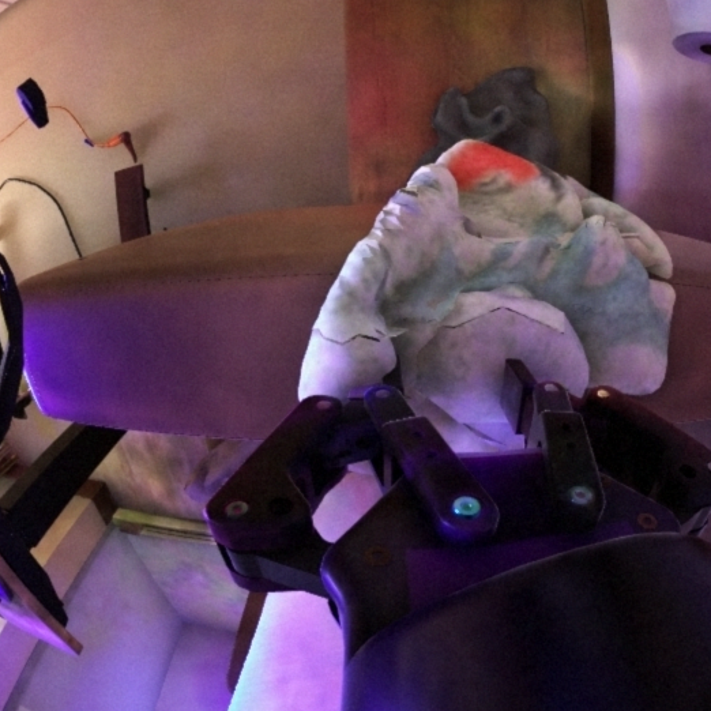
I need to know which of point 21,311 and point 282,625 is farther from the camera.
point 282,625
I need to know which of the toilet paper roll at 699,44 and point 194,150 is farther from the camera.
point 194,150
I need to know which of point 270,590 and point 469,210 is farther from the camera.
point 469,210
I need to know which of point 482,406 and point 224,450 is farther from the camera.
point 224,450
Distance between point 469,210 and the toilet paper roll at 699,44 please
460 mm
